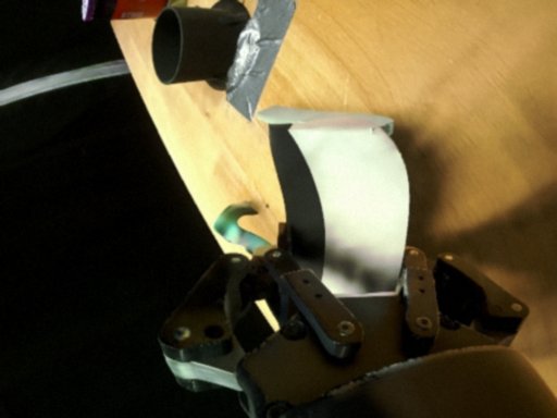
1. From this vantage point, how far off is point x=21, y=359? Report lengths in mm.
~293mm
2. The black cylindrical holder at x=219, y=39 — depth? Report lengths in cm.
~20.6cm
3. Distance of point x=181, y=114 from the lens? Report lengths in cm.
~36.0cm
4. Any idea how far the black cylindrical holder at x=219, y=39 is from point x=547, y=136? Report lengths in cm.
~25.7cm
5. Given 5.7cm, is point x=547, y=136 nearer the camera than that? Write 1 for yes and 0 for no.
0
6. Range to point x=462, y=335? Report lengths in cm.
~7.0cm
